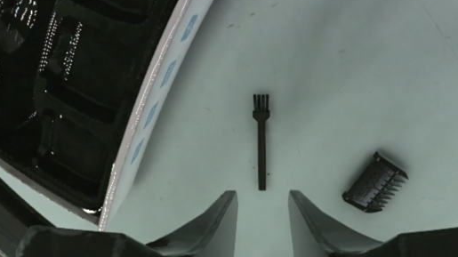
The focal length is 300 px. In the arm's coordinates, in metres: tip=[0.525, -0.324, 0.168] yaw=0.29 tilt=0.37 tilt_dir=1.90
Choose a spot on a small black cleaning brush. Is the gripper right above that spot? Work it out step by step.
Small black cleaning brush: pixel (261, 133)
Spot straight below the gripper: (264, 130)
Offset right in the picture ≈ -0.002 m
Offset up in the picture ≈ -0.004 m
Picture right, in the arm's axes = (cos(yaw), sin(yaw)) = (cos(0.29), sin(0.29)) = (0.958, 0.286)
Picture up, in the arm's axes = (-sin(yaw), cos(yaw)) = (-0.286, 0.958)
Move = offset right * picture right + offset up * picture up = -0.002 * (0.958, 0.286) + (-0.004) * (-0.286, 0.958) = (-0.001, -0.004) m
Target = tip + move = (0.525, -0.324) + (-0.001, -0.004) = (0.524, -0.328) m
Distance to move = sqrt((-0.001)^2 + (-0.004)^2) = 0.004 m
Lined up (within 0.02 m)? 0.004 < 0.02, so yes
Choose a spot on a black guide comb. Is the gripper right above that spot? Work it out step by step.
Black guide comb: pixel (369, 196)
Spot straight below the gripper: (264, 130)
Offset right in the picture ≈ 0.085 m
Offset up in the picture ≈ -0.054 m
Picture right, in the arm's axes = (cos(yaw), sin(yaw)) = (cos(0.29), sin(0.29)) = (0.958, 0.286)
Picture up, in the arm's axes = (-sin(yaw), cos(yaw)) = (-0.286, 0.958)
Move = offset right * picture right + offset up * picture up = 0.085 * (0.958, 0.286) + (-0.054) * (-0.286, 0.958) = (0.097, -0.027) m
Target = tip + move = (0.525, -0.324) + (0.097, -0.027) = (0.622, -0.351) m
Distance to move = sqrt(0.097^2 + (-0.027)^2) = 0.101 m
Lined up (within 0.02 m)? 0.101 >= 0.02, so no
